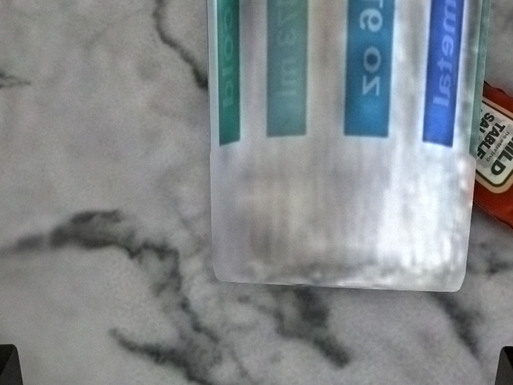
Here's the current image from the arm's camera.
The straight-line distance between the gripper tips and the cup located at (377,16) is 7.9cm.
